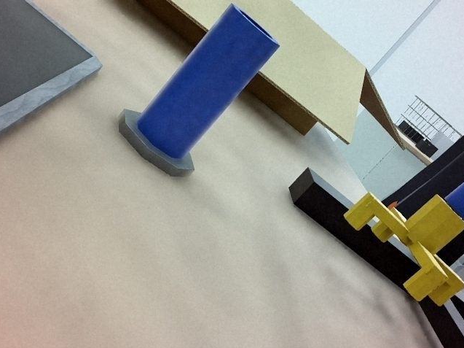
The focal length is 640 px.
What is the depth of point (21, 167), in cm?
23.1
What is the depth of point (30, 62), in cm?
30.3
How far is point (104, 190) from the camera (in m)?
0.264
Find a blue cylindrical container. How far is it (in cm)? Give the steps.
Location: (205, 99)
Edges: (142, 157), (266, 32)
Size in the image = sqrt((266 - 142)^2 + (157 - 32)^2) = 176 px
Real size ≈ 8.6 cm
Distance from the camera = focal length * real size / size in the image = 640 * 8.6 / 176 = 31.3 cm
